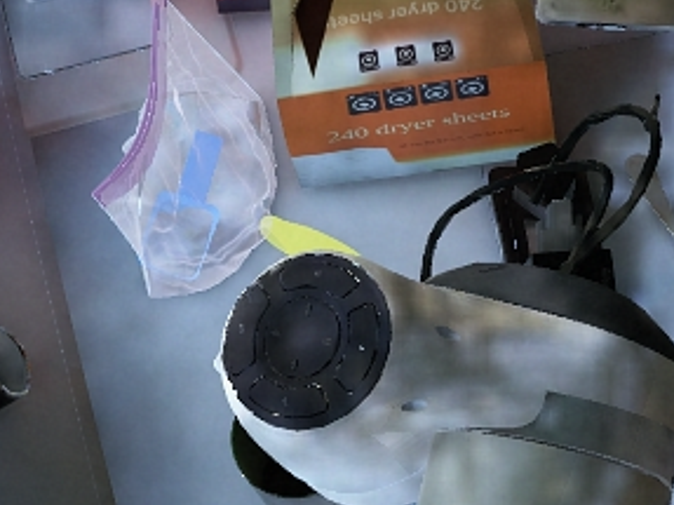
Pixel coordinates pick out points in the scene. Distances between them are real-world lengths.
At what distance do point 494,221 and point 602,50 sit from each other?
148 millimetres

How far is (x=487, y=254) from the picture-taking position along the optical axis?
1.363m

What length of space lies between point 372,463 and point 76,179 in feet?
2.131

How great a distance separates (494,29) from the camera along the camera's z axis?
50.26 inches

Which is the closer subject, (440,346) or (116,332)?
(440,346)

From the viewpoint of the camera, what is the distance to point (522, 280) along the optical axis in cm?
80.1

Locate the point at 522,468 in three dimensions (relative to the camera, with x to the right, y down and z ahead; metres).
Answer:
(0.069, 0.080, 0.764)

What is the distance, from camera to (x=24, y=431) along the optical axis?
125.5cm

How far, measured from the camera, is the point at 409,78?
4.164 ft

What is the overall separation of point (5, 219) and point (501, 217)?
32.3 cm

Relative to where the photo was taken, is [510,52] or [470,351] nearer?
[470,351]

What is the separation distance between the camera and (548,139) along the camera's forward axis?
135.7 cm

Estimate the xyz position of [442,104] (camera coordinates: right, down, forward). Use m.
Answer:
(0.067, -0.093, 1.301)

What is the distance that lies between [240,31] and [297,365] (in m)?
0.704

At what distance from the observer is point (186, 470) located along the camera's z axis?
4.326 feet

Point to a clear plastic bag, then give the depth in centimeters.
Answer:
[163,205], 127.5 centimeters

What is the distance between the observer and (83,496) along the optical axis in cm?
127.9

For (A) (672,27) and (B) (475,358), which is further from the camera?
(A) (672,27)
